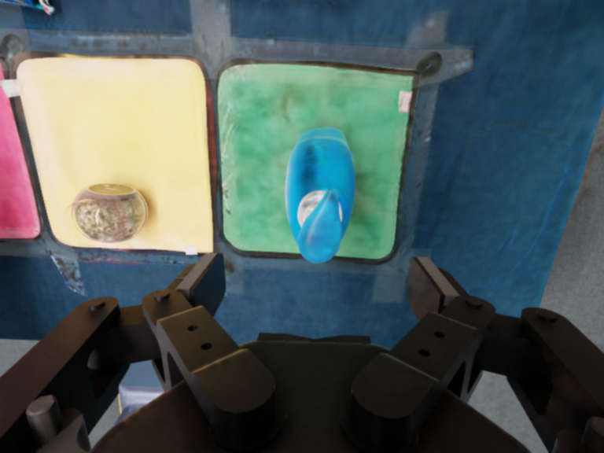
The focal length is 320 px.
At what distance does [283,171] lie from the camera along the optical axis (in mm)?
487

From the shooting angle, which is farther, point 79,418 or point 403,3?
point 403,3

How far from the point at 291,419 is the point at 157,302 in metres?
0.06

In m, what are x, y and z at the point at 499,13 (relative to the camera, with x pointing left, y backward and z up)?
(-0.254, -0.417, 0.274)

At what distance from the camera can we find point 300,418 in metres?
0.06

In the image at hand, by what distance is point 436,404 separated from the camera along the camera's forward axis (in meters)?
0.07

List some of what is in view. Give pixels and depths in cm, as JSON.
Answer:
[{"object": "green mat", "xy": [267, 112], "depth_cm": 46.4}, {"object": "glass jar", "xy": [117, 213], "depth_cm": 44.2}]

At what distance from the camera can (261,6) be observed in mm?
427

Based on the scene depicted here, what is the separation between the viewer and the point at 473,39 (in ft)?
1.40

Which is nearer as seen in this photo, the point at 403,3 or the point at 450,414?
the point at 450,414

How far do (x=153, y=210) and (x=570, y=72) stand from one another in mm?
631

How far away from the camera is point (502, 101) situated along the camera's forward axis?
44.9cm

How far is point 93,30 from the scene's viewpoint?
0.45 meters

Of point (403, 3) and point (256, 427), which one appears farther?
point (403, 3)

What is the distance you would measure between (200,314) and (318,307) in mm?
493

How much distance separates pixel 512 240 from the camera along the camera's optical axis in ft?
1.67

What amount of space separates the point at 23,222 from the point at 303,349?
0.65 m

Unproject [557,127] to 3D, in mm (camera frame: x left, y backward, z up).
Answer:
(-361, -456, 139)
